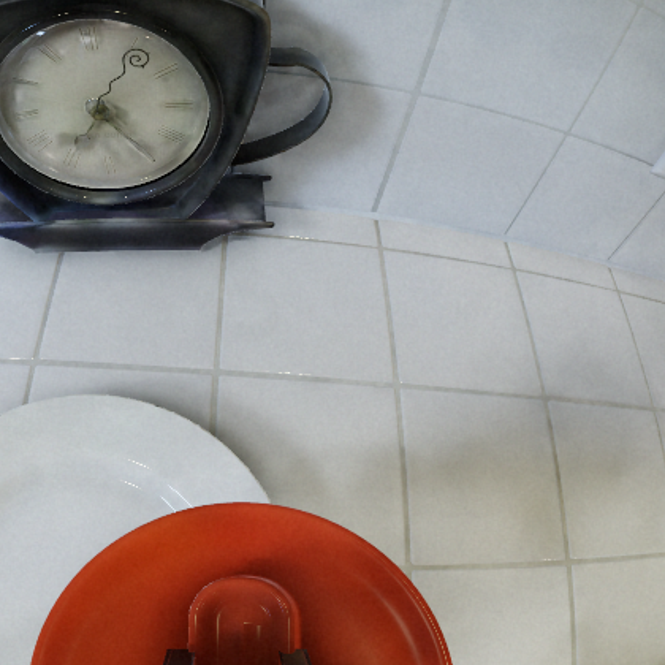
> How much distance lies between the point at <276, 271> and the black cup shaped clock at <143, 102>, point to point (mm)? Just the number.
147
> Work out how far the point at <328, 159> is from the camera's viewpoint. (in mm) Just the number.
371
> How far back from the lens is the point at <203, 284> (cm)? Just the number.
35
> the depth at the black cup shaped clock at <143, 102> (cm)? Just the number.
26
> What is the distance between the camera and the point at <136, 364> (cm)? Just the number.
31
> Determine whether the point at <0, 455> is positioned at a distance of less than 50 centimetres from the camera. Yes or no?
yes
